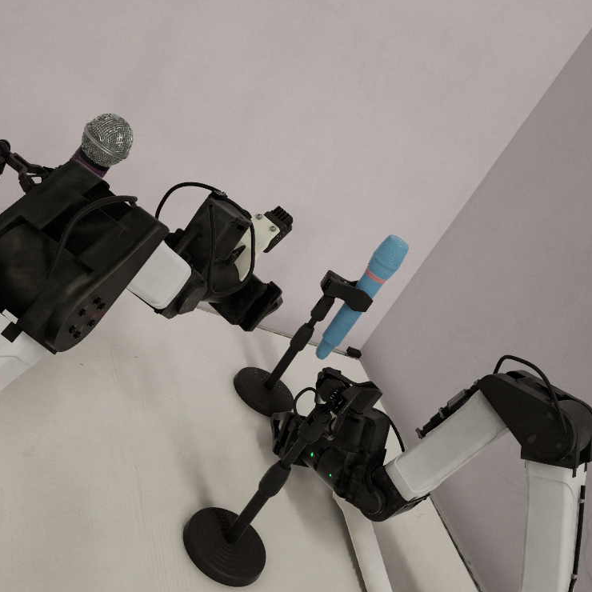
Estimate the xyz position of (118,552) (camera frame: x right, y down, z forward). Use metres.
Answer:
(-0.200, 0.289, 0.889)

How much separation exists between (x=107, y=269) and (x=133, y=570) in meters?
0.453

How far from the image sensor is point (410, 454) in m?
1.000

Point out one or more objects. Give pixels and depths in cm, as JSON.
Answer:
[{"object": "purple glitter microphone", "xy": [96, 152], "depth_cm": 80.6}, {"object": "blue microphone", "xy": [392, 257], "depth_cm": 118.8}]

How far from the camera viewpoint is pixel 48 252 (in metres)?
0.565

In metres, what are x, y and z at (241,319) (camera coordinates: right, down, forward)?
(-0.067, 0.029, 0.969)

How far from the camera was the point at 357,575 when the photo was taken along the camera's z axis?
1.078 meters

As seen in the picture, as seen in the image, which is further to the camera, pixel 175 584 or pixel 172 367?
pixel 172 367

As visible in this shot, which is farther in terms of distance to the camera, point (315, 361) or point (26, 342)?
point (315, 361)

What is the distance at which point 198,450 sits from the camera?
3.645ft

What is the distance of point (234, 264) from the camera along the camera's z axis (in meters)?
0.963

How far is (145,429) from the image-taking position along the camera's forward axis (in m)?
1.086

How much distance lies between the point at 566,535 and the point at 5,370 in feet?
2.096

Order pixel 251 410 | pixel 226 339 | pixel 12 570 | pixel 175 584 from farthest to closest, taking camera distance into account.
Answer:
pixel 226 339, pixel 251 410, pixel 175 584, pixel 12 570

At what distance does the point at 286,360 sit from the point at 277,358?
0.172 m

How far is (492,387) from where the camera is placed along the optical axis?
0.912 metres

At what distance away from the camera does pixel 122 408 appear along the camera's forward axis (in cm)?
109.6

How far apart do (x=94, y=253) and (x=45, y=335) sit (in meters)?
0.068
